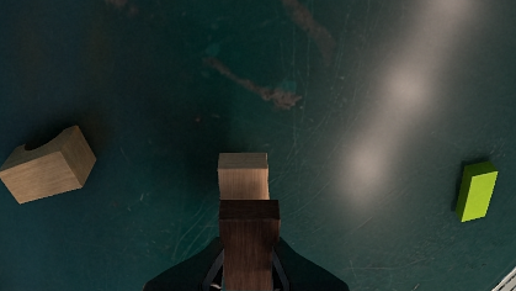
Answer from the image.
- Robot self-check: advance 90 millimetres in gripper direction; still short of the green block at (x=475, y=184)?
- no
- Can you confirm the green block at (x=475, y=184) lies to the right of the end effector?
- yes
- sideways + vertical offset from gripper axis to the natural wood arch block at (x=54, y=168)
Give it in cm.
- 11.5 centimetres left and 3.9 centimetres up
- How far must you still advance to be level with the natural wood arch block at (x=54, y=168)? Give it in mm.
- 18 millimetres
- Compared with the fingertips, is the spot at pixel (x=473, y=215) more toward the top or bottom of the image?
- top
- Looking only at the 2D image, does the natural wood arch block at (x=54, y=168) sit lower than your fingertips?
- no
